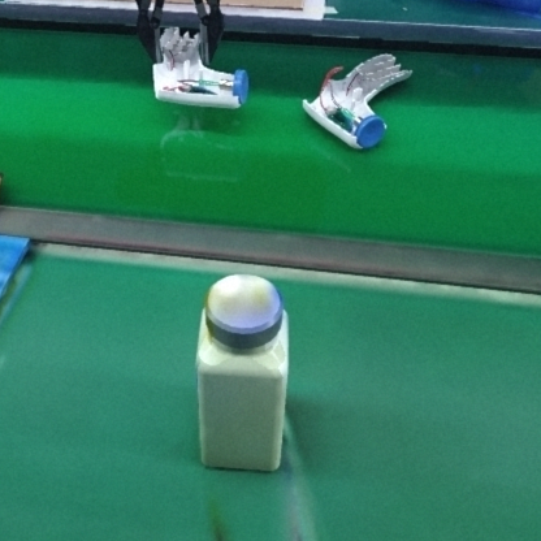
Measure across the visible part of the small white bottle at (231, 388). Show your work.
Actual size ≈ 4.7 cm
Endpoints: (196, 387), (285, 390)
Size in the image = √((285 − 196)² + (390 − 387)²) = 89 px
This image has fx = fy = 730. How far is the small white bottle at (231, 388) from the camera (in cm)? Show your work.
Depth = focal length × actual size / size in the image = 730 × 4.7 / 89 = 38.6 cm
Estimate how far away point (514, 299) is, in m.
0.53
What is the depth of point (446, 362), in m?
0.49
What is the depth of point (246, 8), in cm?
85.0
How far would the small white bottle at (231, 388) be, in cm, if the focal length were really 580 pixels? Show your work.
Depth = focal length × actual size / size in the image = 580 × 4.7 / 89 = 30.6 cm
